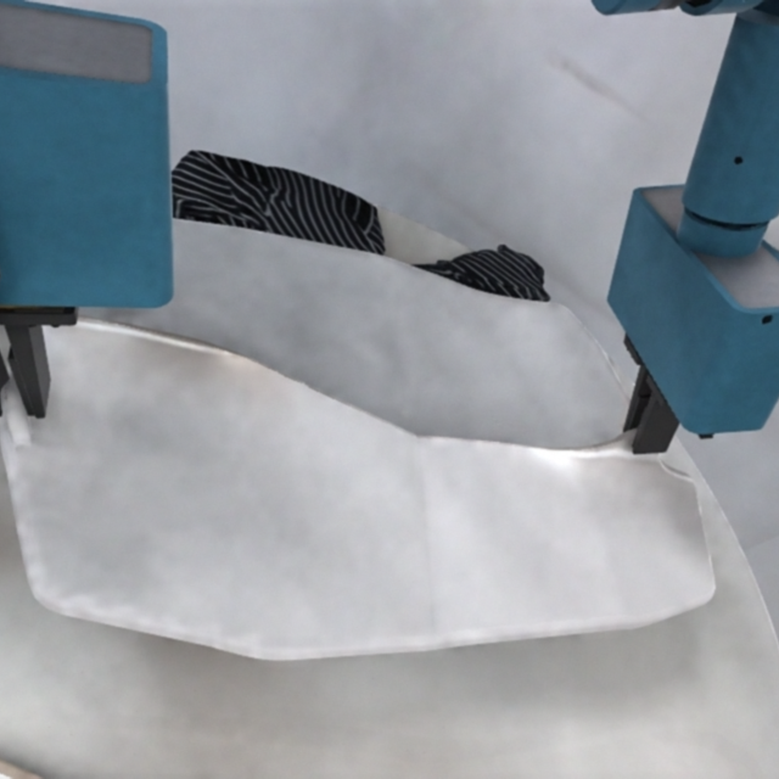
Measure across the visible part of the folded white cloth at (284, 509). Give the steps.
Physical size ≈ 42.1 cm
Edge pixels: (1, 451), (711, 598)
Size in the image = √((711 − 1)² + (598 − 451)²) = 725 px
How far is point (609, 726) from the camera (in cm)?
43.2
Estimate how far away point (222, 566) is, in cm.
28.3
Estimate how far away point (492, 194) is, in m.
0.85
